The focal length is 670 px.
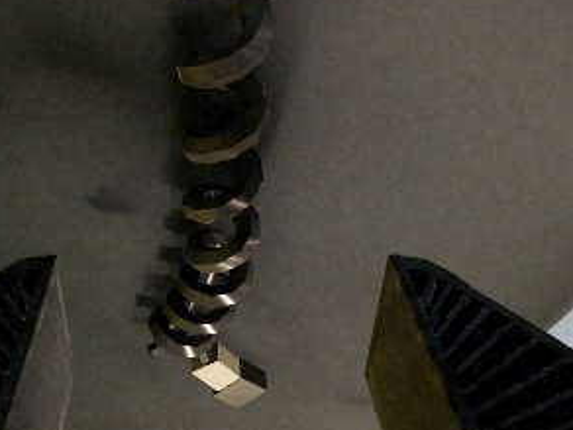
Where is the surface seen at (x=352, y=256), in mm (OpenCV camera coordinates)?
(15, 10, 162)

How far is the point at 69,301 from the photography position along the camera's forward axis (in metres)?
0.164

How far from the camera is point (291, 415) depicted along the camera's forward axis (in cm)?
21.0

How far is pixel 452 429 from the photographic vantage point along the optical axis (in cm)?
8.1

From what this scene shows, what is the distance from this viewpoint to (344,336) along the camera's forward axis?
0.184 metres

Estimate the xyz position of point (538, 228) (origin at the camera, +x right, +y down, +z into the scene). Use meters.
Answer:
(0.056, 0.003, 0.161)

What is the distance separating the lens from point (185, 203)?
13.2 centimetres

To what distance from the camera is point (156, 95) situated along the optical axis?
125 millimetres

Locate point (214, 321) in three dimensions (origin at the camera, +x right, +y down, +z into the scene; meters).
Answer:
(-0.017, 0.024, 0.153)

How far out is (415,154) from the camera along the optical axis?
14.2cm

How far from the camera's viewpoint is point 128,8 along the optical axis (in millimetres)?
113

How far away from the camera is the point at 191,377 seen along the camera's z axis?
0.192 meters

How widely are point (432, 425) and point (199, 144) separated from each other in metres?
0.060
